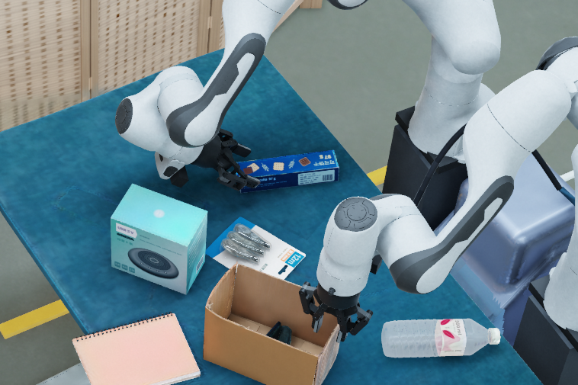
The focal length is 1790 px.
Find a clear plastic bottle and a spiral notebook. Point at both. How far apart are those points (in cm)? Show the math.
Clear plastic bottle: pixel (426, 342), depth ≈ 335.9 cm
Spiral notebook: pixel (148, 361), depth ≈ 335.8 cm
Gap in the image plane ≈ 52.2 cm
Depth gap = 335.9 − 335.8 = 0.1 cm
Straight-line distance = √(gap in the image plane² + depth gap²) = √(52.2² + 0.1²) = 52.2 cm
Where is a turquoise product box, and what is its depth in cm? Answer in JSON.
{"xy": [170, 252], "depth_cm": 339.5}
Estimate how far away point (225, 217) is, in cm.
360.9
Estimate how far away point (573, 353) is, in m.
3.453
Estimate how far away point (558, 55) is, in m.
2.972
